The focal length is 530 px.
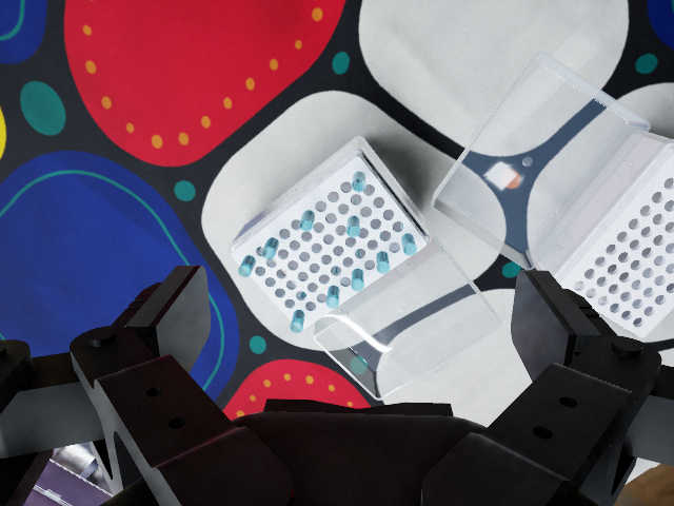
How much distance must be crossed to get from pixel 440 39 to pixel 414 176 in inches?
3.79

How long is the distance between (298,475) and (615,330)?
1.440 ft

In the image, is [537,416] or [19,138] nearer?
[537,416]

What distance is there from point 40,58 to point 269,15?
16.8cm

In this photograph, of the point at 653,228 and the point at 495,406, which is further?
the point at 495,406

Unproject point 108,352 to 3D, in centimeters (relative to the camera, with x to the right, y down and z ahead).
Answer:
(-4.3, 1.9, 10.0)

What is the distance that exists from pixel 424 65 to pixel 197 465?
0.35m

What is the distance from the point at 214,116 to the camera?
38.8 centimetres

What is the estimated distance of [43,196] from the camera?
1.369 ft

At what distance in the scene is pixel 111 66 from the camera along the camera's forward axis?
378mm

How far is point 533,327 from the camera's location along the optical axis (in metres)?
0.13

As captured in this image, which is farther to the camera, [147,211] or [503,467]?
[147,211]

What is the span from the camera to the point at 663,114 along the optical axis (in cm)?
37.4

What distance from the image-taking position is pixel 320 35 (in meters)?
0.36

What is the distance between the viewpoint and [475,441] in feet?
0.22

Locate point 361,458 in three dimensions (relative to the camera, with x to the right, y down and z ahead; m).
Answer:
(0.004, 0.029, 0.076)

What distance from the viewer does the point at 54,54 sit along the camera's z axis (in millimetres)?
376

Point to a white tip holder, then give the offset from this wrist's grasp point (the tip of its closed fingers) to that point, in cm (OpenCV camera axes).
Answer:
(563, 188), offset (15.7, -5.7, 22.8)
